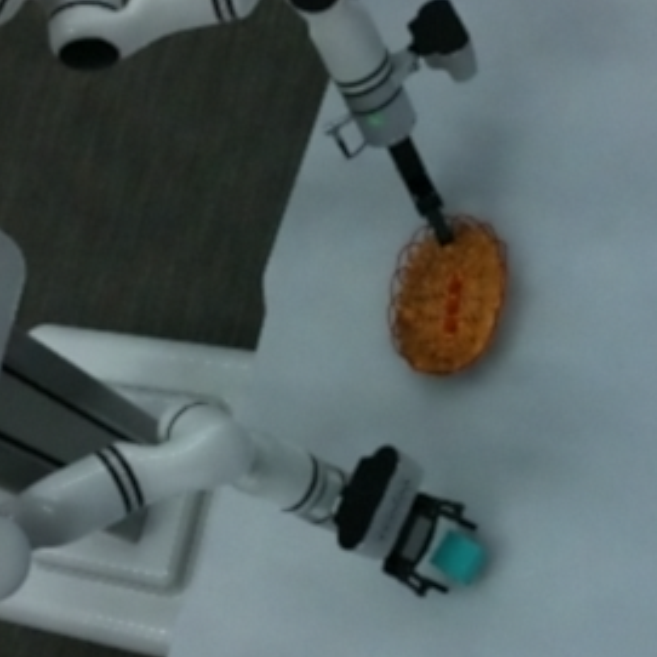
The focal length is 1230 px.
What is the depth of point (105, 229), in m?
2.422
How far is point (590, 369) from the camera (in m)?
1.275
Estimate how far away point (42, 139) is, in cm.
252.5
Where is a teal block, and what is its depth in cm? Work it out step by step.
Location: (447, 558)
Opposite edges: (439, 545), (479, 571)
Span in pixels = √((479 - 439)² + (571 - 545)²) = 48 px
Real span ≈ 5.0 cm
Depth = focal length × real span / span in pixels = 1230 × 5.0 / 48 = 128.1 cm
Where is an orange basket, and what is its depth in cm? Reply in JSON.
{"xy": [466, 275], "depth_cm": 133.7}
